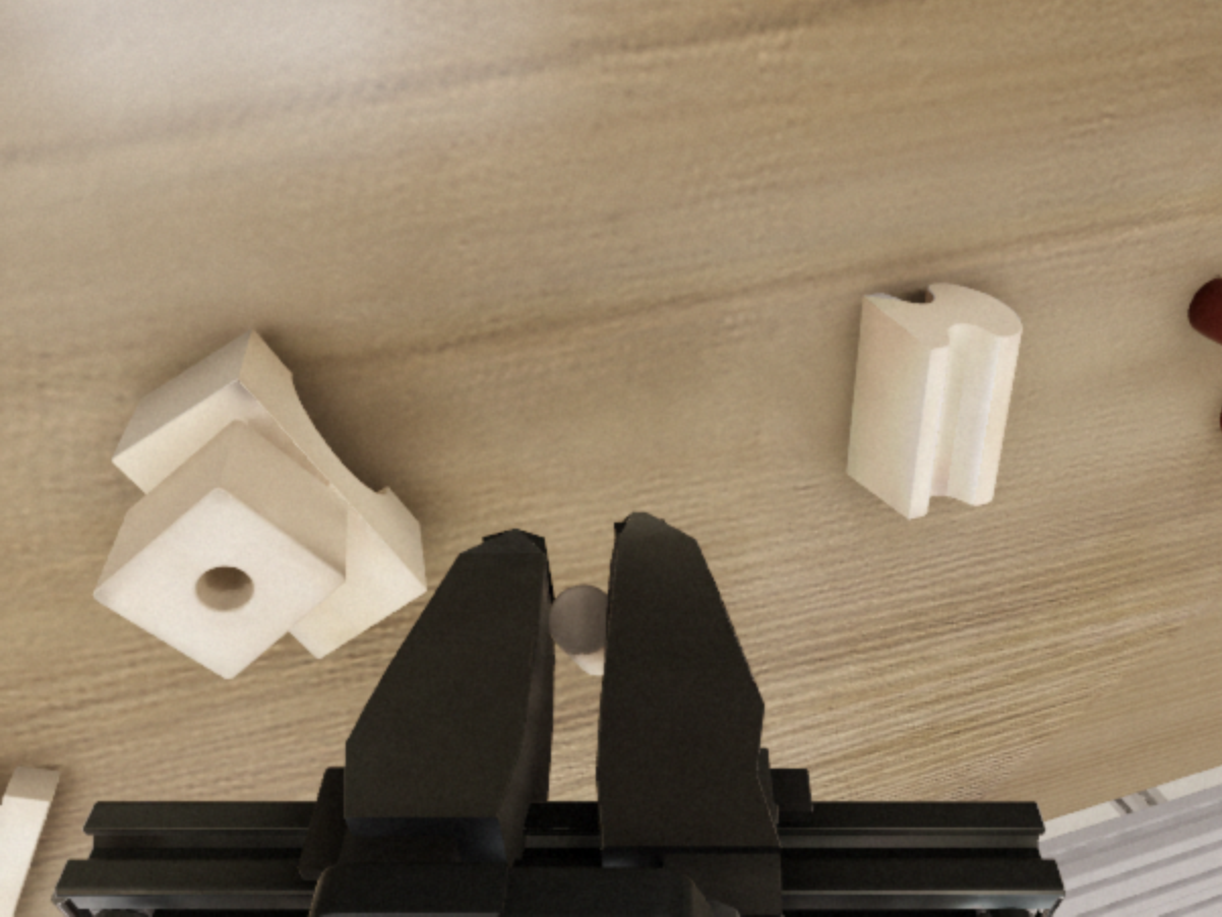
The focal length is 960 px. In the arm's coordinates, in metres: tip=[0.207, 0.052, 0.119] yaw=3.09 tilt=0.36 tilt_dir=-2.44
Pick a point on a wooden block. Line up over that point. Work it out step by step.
Wooden block: pixel (171, 438)
Where the gripper would land: (493, 325)
Gap right in the picture ≈ -0.067 m
Gap up in the picture ≈ -0.005 m
Picture right, in the arm's axes = (cos(yaw), sin(yaw)) = (cos(3.09), sin(3.09)) = (-0.999, 0.052)
Picture up, in the arm's axes = (-sin(yaw), cos(yaw)) = (-0.052, -0.999)
Move = gap right * picture right + gap up * picture up = -0.067 * (-0.999, 0.052) + (-0.005) * (-0.052, -0.999) = (0.067, 0.002) m
Goal = tip + move = (0.207, 0.052) + (0.067, 0.002) = (0.274, 0.054) m
Length of the move = sqrt(0.067^2 + 0.002^2) = 0.067 m
Already lined up (within 0.02 m)? 0.067 >= 0.02, so no
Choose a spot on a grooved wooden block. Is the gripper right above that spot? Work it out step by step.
Grooved wooden block: pixel (950, 425)
Where the gripper would land: (493, 325)
Gap right in the picture ≈ 0.110 m
Gap up in the picture ≈ -0.028 m
Picture right, in the arm's axes = (cos(yaw), sin(yaw)) = (cos(3.09), sin(3.09)) = (-0.999, 0.052)
Picture up, in the arm's axes = (-sin(yaw), cos(yaw)) = (-0.052, -0.999)
Move = gap right * picture right + gap up * picture up = 0.110 * (-0.999, 0.052) + (-0.028) * (-0.052, -0.999) = (-0.108, 0.034) m
Goal = tip + move = (0.207, 0.052) + (-0.108, 0.034) = (0.099, 0.086) m
Length of the move = sqrt((-0.108)^2 + 0.034^2) = 0.113 m
Lined up (within 0.02 m)? 0.113 >= 0.02, so no
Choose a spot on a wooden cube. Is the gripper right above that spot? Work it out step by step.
Wooden cube: pixel (194, 590)
Where the gripper would land: (493, 325)
Gap right in the picture ≈ -0.062 m
Gap up in the picture ≈ -0.022 m
Picture right, in the arm's axes = (cos(yaw), sin(yaw)) = (cos(3.09), sin(3.09)) = (-0.999, 0.052)
Picture up, in the arm's axes = (-sin(yaw), cos(yaw)) = (-0.052, -0.999)
Move = gap right * picture right + gap up * picture up = -0.062 * (-0.999, 0.052) + (-0.022) * (-0.052, -0.999) = (0.063, 0.019) m
Goal = tip + move = (0.207, 0.052) + (0.063, 0.019) = (0.270, 0.071) m
Length of the move = sqrt(0.063^2 + 0.019^2) = 0.066 m
Lined up (within 0.02 m)? 0.066 >= 0.02, so no
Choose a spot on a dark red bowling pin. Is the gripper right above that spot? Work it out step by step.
Dark red bowling pin: pixel (1214, 310)
Where the gripper would land: (493, 325)
Gap right in the picture ≈ 0.199 m
Gap up in the picture ≈ -0.012 m
Picture right, in the arm's axes = (cos(yaw), sin(yaw)) = (cos(3.09), sin(3.09)) = (-0.999, 0.052)
Picture up, in the arm's axes = (-sin(yaw), cos(yaw)) = (-0.052, -0.999)
Move = gap right * picture right + gap up * picture up = 0.199 * (-0.999, 0.052) + (-0.012) * (-0.052, -0.999) = (-0.198, 0.022) m
Goal = tip + move = (0.207, 0.052) + (-0.198, 0.022) = (0.009, 0.074) m
Length of the move = sqrt((-0.198)^2 + 0.022^2) = 0.199 m
Lined up (within 0.02 m)? 0.199 >= 0.02, so no
